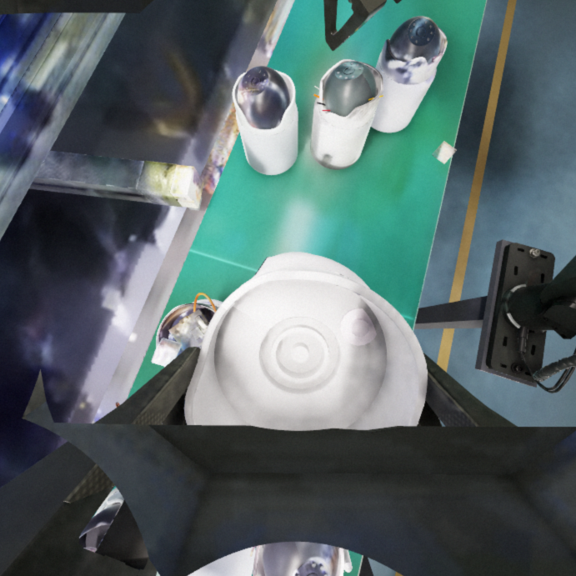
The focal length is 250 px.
> How much farther from the camera is the point at 553,222 than the point at 411,340?
1107mm.
> How much farther from the camera is the dark dome at pixel 420,37 than the point at 110,541?
245mm.
> How much farther from the camera is the point at 348,177 than the point at 166,172?
72mm.
